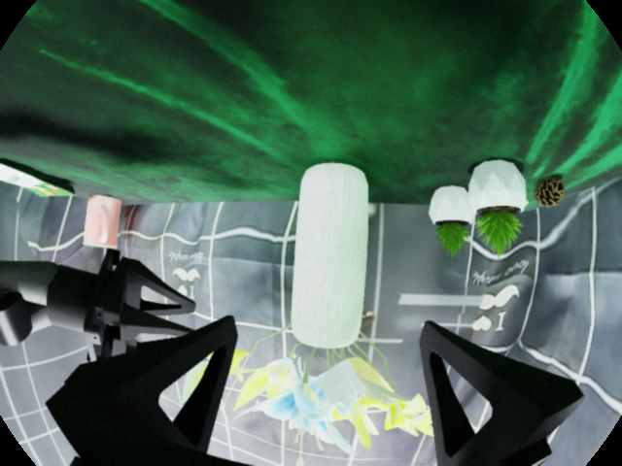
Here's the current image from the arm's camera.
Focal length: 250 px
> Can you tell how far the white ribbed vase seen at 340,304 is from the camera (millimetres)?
218
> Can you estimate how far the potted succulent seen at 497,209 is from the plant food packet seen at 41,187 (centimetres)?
68.3
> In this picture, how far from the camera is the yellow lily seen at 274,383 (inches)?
10.3
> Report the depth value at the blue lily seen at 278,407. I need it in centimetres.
21.2
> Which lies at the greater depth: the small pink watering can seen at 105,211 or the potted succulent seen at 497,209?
small pink watering can
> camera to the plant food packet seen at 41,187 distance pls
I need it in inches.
10.3
